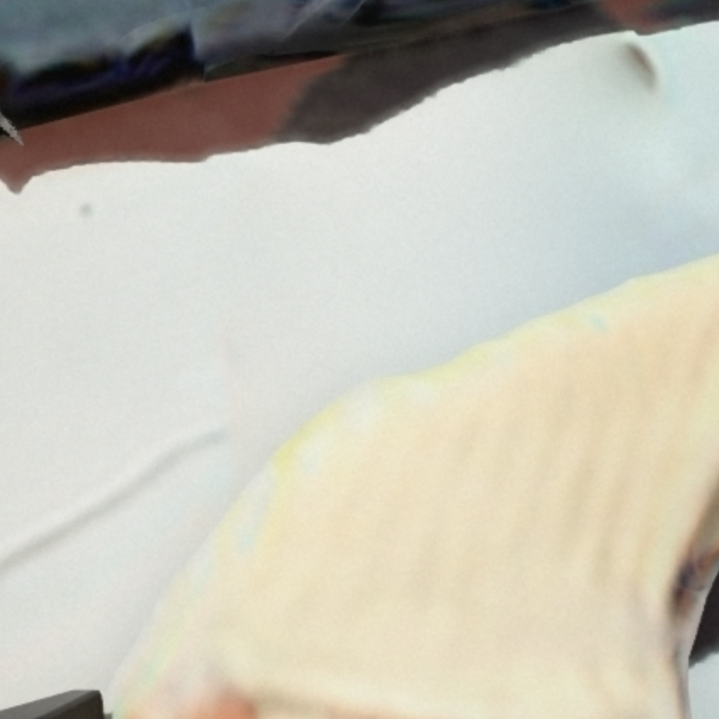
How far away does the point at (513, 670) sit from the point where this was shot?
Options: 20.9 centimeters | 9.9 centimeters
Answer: 9.9 centimeters
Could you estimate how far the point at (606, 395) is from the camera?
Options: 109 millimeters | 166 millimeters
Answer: 109 millimeters
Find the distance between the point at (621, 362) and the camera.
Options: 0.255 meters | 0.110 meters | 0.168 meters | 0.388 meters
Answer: 0.110 meters
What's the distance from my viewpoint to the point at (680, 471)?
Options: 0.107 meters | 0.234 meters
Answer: 0.107 meters
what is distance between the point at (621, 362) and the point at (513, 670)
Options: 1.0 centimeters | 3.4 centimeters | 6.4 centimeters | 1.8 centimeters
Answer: 3.4 centimeters
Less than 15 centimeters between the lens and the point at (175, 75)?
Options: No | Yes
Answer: No
